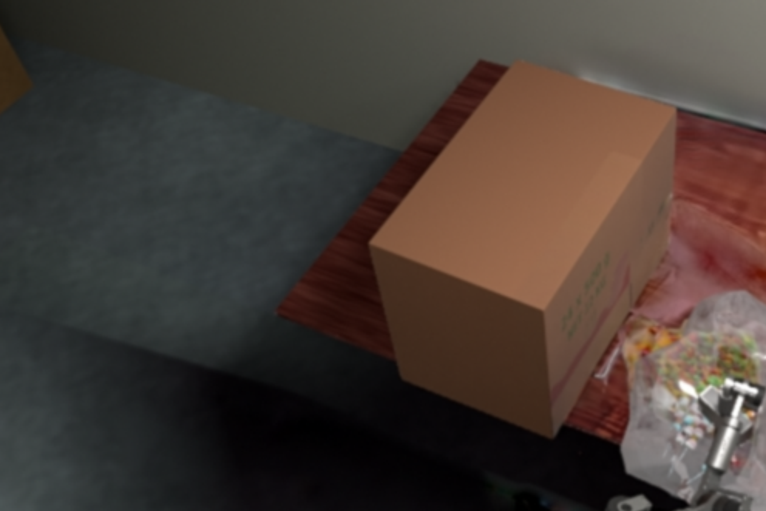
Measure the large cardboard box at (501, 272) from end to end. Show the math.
Real size ≈ 94.4 cm
Opposite edges: (431, 390), (612, 88)
Apparent size = √((612 - 431)² + (390 - 88)²) = 352 px
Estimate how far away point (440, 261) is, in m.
2.783
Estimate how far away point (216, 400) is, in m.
4.078
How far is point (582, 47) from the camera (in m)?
3.893
